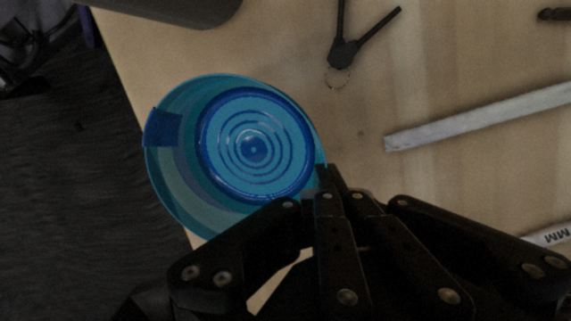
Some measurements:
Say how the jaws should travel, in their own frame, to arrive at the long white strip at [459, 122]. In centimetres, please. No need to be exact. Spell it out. thirteen centimetres right, one centimetre up and eight centimetres forward
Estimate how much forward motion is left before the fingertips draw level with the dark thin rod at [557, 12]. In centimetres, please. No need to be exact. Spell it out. eight centimetres
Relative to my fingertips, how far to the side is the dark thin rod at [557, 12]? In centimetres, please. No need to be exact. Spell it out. eighteen centimetres right
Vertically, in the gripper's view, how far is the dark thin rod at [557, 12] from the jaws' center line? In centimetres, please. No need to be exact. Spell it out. ten centimetres up
